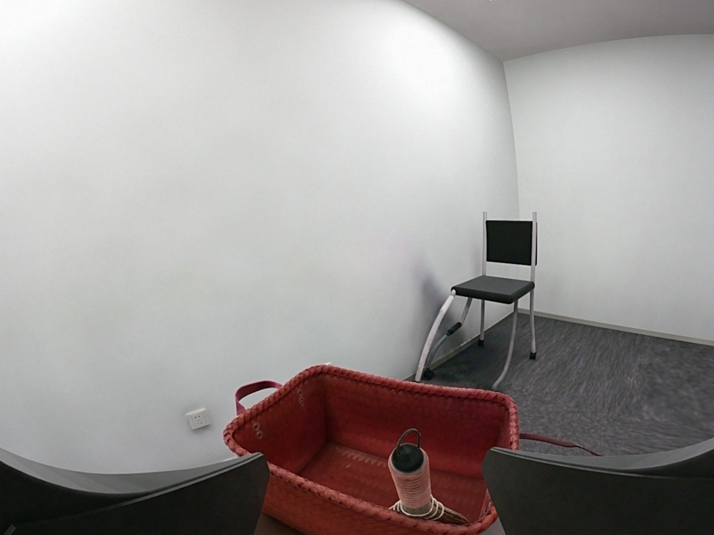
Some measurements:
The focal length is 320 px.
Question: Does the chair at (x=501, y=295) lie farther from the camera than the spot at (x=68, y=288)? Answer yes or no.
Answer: Yes.

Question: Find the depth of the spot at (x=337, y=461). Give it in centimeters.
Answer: I'd estimate 53.4 cm.

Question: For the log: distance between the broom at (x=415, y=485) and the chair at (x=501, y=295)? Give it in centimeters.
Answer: ~184.2 cm

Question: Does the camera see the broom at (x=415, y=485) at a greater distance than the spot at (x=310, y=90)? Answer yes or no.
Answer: No.

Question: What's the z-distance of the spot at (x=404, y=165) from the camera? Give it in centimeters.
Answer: Estimated at 189.2 cm.

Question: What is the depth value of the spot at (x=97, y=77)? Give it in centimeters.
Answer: Its depth is about 81.4 cm.

